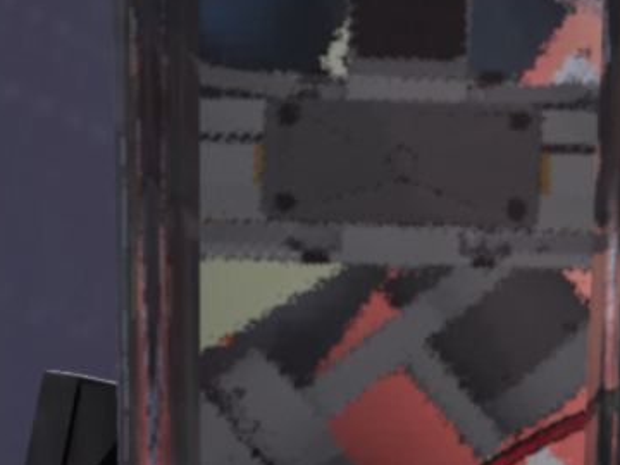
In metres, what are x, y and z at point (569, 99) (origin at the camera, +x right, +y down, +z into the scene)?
(0.026, -0.014, 0.138)

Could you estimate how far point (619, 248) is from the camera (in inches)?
5.53

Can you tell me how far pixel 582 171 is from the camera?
0.139 m

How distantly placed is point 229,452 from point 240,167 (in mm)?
30

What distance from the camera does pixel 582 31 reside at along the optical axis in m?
0.137

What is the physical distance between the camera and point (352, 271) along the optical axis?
143 millimetres

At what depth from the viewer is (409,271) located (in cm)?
14.2

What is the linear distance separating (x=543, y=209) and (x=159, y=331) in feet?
0.138

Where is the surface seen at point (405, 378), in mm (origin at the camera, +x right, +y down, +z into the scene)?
(10, 15, 144)

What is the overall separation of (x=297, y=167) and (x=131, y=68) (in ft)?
0.064

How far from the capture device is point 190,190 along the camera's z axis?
0.143 meters

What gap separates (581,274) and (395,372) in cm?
2.2

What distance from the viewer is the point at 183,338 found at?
0.146m

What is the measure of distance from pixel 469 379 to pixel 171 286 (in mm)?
33

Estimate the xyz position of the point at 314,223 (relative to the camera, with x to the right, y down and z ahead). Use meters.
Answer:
(0.000, -0.001, 0.142)

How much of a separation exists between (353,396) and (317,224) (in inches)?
0.74

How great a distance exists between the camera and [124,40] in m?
0.140

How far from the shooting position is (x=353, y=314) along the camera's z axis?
0.471 feet
